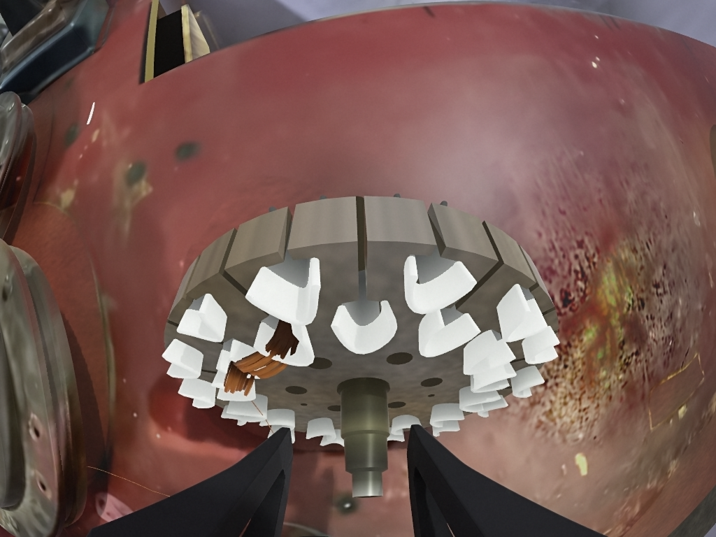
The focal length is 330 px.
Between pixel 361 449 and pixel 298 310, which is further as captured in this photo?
pixel 361 449

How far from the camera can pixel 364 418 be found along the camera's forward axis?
96 mm

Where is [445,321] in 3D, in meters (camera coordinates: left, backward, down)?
(-0.023, -0.084, 0.014)

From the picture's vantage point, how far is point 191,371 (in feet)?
0.28

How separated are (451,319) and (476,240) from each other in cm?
2.5

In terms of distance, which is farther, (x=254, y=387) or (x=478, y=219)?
(x=254, y=387)

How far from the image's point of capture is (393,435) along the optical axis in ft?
0.49

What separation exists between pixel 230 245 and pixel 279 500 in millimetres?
76

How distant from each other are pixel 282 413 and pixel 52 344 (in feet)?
0.46

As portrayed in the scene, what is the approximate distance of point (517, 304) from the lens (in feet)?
0.23

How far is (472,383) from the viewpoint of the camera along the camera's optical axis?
0.333 feet

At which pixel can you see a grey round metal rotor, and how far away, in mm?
[342, 283], 70 mm

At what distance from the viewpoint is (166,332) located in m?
0.08

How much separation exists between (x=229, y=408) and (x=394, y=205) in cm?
9.7

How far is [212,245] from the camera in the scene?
0.256 ft

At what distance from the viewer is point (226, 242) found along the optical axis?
7.4cm

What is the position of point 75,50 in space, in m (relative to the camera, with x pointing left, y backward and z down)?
(0.322, -0.215, -0.249)
